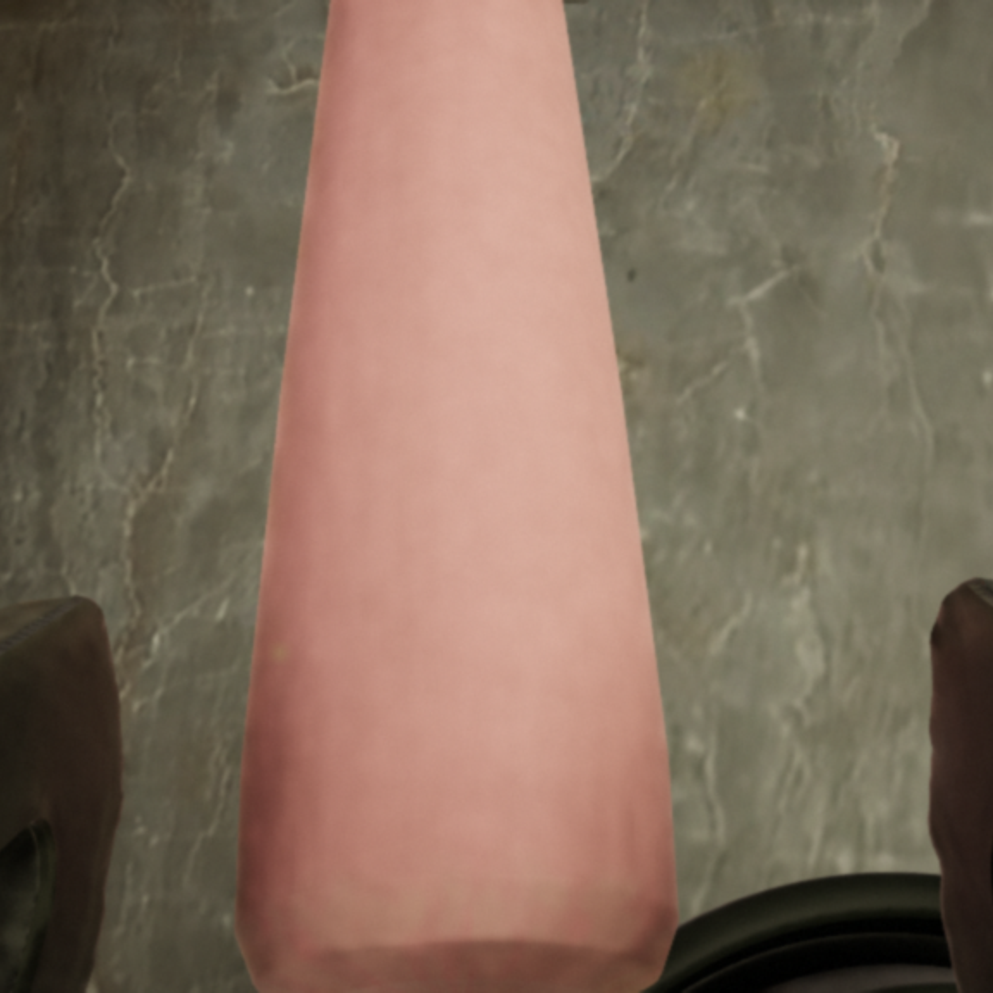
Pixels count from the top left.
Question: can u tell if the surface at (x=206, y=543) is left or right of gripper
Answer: left

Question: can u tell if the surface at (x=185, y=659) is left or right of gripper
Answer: left

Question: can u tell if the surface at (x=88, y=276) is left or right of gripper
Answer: left

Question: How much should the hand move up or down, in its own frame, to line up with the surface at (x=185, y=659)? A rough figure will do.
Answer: 10cm down

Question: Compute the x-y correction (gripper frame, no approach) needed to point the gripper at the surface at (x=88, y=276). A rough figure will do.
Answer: 9cm left; 5cm down

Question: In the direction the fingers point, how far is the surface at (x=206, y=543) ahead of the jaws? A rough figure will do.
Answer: 16cm

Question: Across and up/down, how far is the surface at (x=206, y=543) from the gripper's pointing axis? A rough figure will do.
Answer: 6cm left; 9cm down

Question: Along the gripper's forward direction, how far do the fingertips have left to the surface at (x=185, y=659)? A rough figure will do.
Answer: 15cm

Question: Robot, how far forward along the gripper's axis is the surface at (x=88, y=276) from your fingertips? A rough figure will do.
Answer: 21cm

